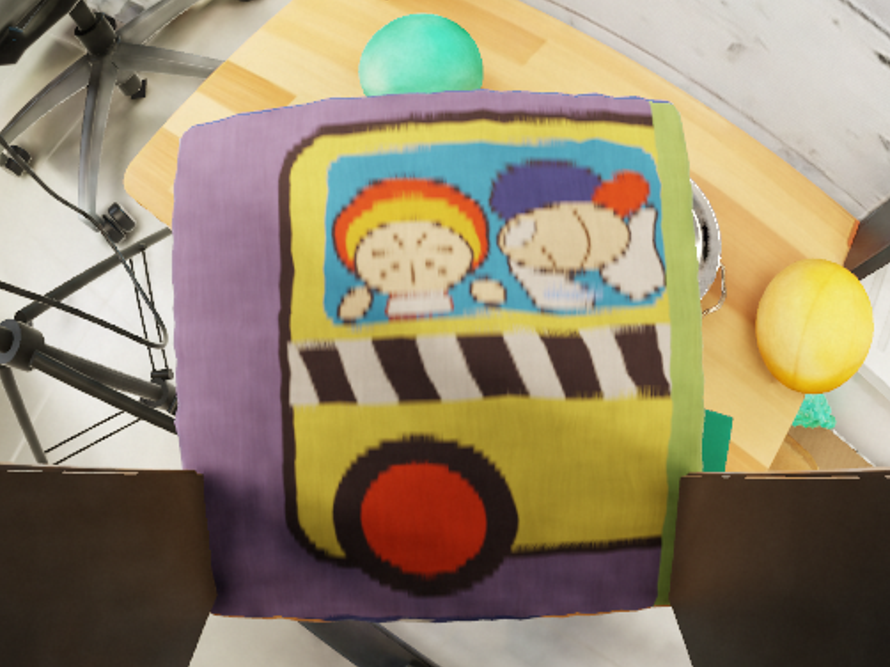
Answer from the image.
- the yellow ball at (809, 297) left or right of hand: Right
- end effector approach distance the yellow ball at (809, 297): 14.5 cm
